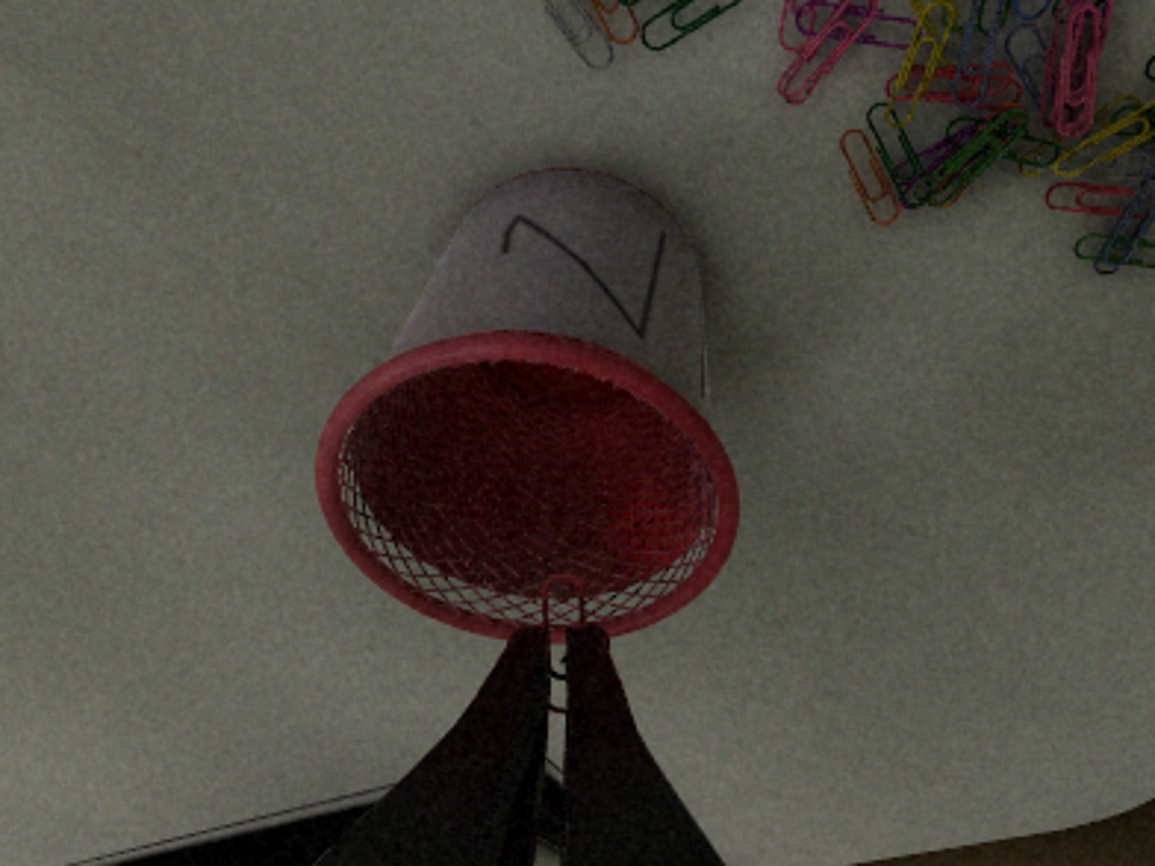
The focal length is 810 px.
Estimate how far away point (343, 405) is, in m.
0.16
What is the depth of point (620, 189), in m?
0.22
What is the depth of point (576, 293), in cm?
17.6
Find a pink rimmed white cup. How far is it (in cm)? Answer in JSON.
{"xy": [590, 387], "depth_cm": 26.7}
